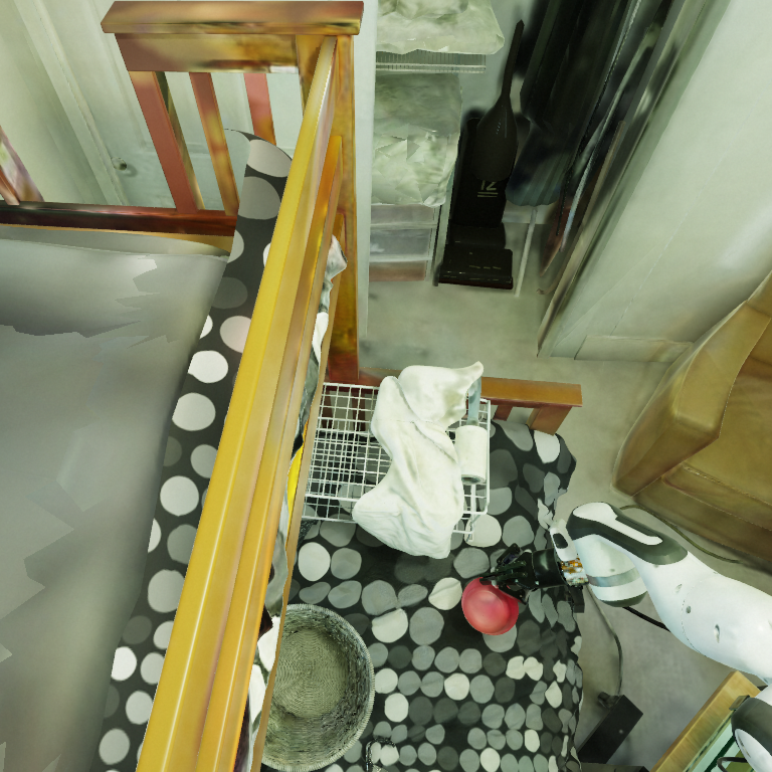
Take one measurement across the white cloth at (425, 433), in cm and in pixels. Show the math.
True size ≈ 39.6 cm
Endpoints: (401, 550), (440, 367)
Size in pixels = √((440 - 401)² + (550 - 367)²) = 187 px
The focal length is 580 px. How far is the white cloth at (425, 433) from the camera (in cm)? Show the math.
Distance from the camera = focal length · true size / size in pixels = 580 · 39.6 / 187 = 122.8 cm
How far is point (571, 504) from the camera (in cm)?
226.7
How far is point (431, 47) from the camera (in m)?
1.815
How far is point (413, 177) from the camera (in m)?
2.192
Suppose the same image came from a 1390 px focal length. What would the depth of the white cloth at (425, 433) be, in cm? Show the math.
Distance from the camera = focal length · true size / size in pixels = 1390 · 39.6 / 187 = 294.4 cm
